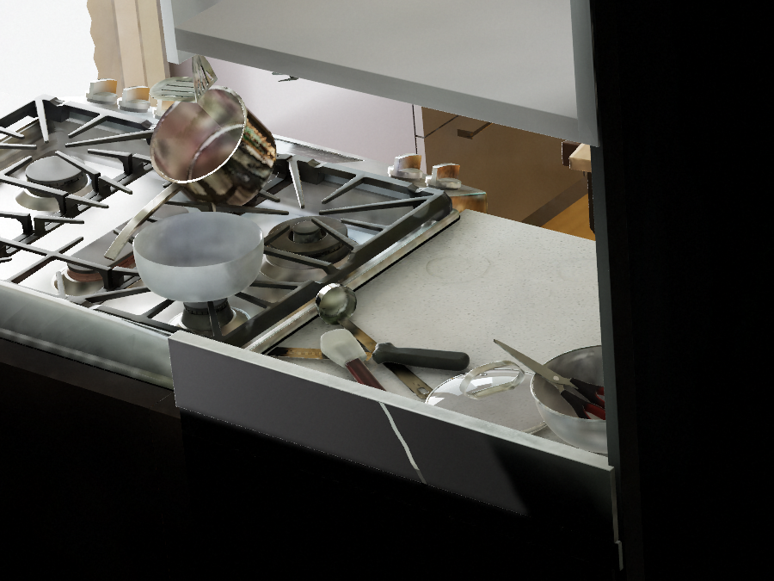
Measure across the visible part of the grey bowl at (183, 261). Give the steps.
True size ≈ 17.3 cm
Opposite edges: (134, 256), (263, 256)
Apparent size = 263 - 134 = 129 px
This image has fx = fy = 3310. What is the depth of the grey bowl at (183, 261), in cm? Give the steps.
Distance = focal length · true size / apparent size = 3310 · 17.3 / 129 = 443.9 cm
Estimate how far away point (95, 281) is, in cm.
468.7
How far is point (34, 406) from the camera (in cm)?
453.3
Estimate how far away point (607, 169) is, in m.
3.711
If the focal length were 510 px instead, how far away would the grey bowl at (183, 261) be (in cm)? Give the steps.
Distance = focal length · true size / apparent size = 510 · 17.3 / 129 = 68.4 cm
